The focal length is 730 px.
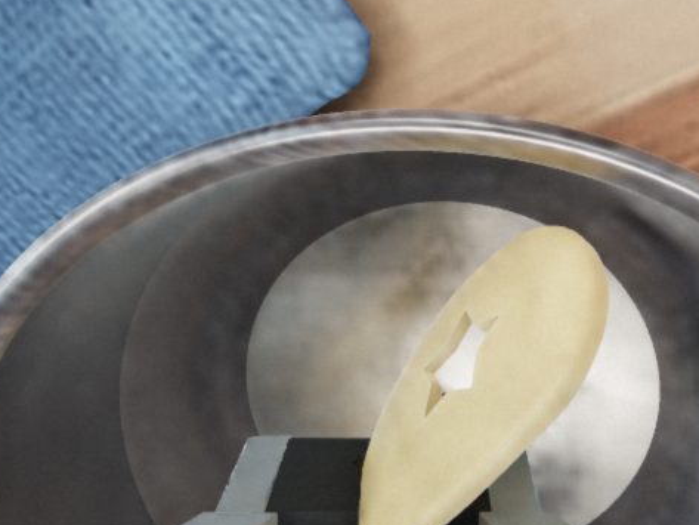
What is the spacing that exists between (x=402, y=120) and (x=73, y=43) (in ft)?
0.219

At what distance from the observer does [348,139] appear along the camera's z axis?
0.213ft

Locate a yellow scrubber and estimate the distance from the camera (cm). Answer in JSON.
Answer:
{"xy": [461, 435], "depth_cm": 6.0}

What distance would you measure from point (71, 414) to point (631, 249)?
86 millimetres

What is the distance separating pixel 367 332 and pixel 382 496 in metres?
0.056

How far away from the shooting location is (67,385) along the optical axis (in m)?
0.105

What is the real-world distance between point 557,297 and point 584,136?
0.046 feet

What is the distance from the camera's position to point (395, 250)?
0.118 m

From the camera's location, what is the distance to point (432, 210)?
4.49 inches

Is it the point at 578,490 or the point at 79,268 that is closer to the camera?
the point at 79,268

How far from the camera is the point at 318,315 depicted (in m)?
0.125

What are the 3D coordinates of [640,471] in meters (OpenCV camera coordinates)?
(0.051, 0.036, 0.123)

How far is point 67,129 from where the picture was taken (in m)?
0.115

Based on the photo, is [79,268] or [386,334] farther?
[386,334]

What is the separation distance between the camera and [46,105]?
4.50 inches

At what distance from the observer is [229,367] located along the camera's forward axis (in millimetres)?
132

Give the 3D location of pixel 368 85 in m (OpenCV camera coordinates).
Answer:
(0.003, -0.027, 0.110)

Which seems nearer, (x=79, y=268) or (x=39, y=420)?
(x=79, y=268)
